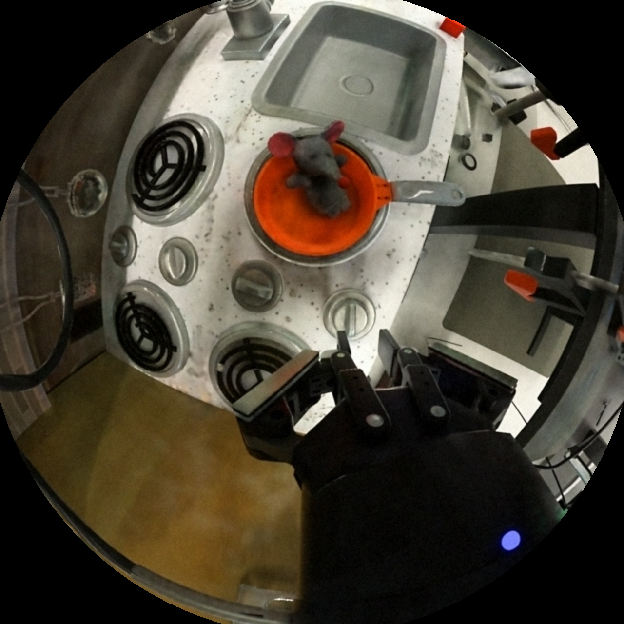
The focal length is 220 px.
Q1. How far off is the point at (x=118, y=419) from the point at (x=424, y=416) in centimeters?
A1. Best guess: 30.5 cm.

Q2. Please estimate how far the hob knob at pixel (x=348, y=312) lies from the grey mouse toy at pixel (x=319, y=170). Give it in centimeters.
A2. It's about 12.1 cm.

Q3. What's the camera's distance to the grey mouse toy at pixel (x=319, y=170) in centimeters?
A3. Approximately 12.3 cm.

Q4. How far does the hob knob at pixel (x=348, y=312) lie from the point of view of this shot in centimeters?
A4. That's 19.8 cm.

